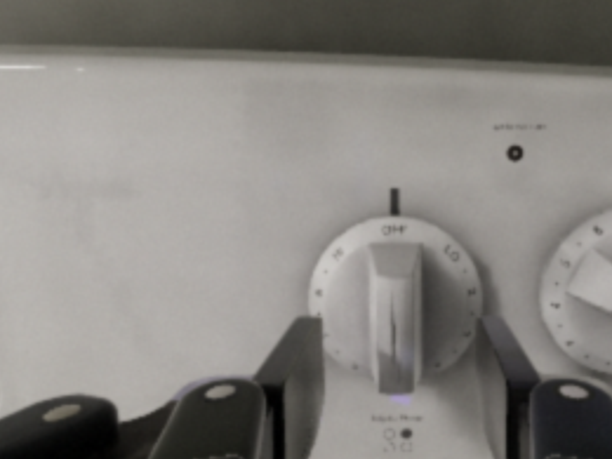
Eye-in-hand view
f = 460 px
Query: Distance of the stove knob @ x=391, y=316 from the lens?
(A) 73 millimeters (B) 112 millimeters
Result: B
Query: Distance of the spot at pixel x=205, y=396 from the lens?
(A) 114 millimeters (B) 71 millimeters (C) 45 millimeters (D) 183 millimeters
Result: B
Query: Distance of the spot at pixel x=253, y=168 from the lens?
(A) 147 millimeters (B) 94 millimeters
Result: A
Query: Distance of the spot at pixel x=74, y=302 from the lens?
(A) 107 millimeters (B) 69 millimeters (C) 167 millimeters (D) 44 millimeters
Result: C
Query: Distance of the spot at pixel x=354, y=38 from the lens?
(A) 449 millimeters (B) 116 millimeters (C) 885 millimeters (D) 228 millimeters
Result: D
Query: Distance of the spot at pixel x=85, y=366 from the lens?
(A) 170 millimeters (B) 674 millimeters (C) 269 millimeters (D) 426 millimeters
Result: A
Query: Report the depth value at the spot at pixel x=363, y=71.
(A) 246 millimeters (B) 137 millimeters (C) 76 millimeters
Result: B
